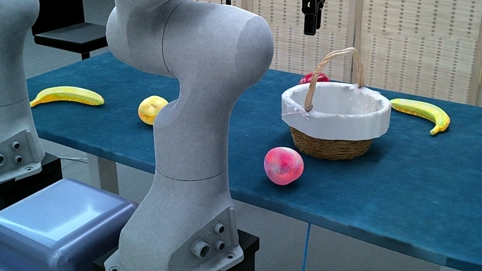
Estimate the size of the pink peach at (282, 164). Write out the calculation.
Physical size ≈ 7.4 cm
Edges: (266, 173), (300, 156)
Size in pixels = √((300 − 266)² + (173 − 156)²) = 38 px
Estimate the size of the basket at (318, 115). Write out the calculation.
Physical size ≈ 21.2 cm
Edges: (293, 138), (369, 88)
Size in pixels = √((369 − 293)² + (138 − 88)²) = 91 px
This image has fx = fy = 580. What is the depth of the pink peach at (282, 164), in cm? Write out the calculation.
Distance = focal length × physical size / size in pixels = 580 × 7.4 / 38 = 112.9 cm
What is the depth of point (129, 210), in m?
1.017
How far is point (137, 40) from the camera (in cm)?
77.1
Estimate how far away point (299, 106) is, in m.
1.229
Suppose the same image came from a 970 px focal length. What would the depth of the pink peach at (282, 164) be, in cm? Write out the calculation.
Distance = focal length × physical size / size in pixels = 970 × 7.4 / 38 = 188.9 cm
